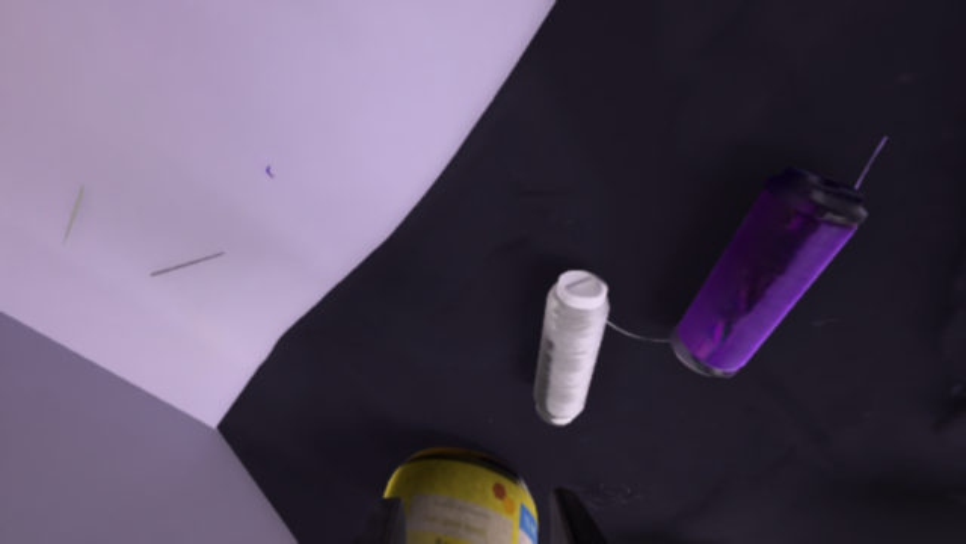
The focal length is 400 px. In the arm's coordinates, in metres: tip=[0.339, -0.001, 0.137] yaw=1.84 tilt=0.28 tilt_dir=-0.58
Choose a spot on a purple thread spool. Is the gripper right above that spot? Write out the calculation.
Purple thread spool: at (781, 227)
Where the gripper would land: (510, 329)
Offset right in the picture ~ 0.062 m
Offset up in the picture ~ 0.056 m
Picture right, in the arm's axes = (cos(yaw), sin(yaw)) = (cos(1.84), sin(1.84)) = (-0.266, 0.964)
Picture up, in the arm's axes = (-sin(yaw), cos(yaw)) = (-0.964, -0.266)
Move = offset right * picture right + offset up * picture up = 0.062 * (-0.266, 0.964) + 0.056 * (-0.964, -0.266) = (-0.070, 0.045) m
Goal = tip + move = (0.339, -0.001) + (-0.070, 0.045) = (0.269, 0.044) m
Length of the move = sqrt((-0.070)**2 + 0.045**2) = 0.083 m
Lined up (within 0.02 m)? 0.083 >= 0.02, so no
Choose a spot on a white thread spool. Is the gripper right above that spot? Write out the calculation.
White thread spool: at (572, 354)
Where the gripper would land: (510, 329)
Offset right in the picture ~ 0.021 m
Offset up in the picture ~ 0.010 m, ignoring height (the point only appears below the landing spot because of the viewpoint)
Picture right, in the arm's axes = (cos(yaw), sin(yaw)) = (cos(1.84), sin(1.84)) = (-0.266, 0.964)
Picture up, in the arm's axes = (-sin(yaw), cos(yaw)) = (-0.964, -0.266)
Move = offset right * picture right + offset up * picture up = 0.021 * (-0.266, 0.964) + 0.010 * (-0.964, -0.266) = (-0.015, 0.018) m
Goal = tip + move = (0.339, -0.001) + (-0.015, 0.018) = (0.324, 0.017) m
Length of the move = sqrt((-0.015)**2 + 0.018**2) = 0.023 m
Lined up (within 0.02 m)? 0.023 >= 0.02, so no
